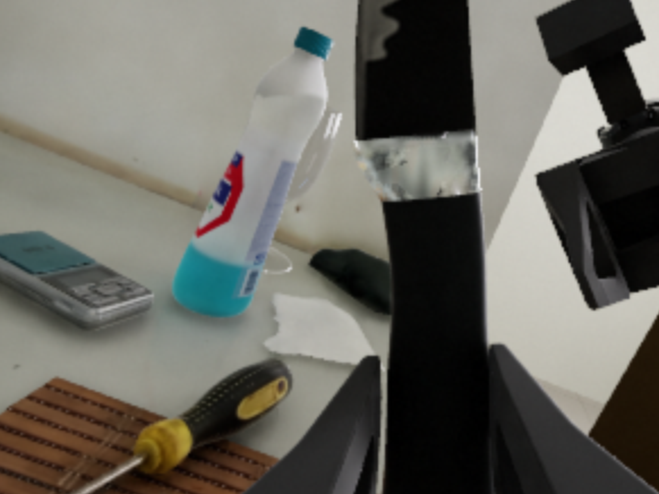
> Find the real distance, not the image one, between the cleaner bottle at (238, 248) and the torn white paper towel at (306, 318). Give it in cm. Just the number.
10.7
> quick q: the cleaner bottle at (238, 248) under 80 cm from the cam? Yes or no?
yes
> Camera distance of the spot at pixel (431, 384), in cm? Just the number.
10.5
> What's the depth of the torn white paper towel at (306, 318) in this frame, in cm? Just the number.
54.5
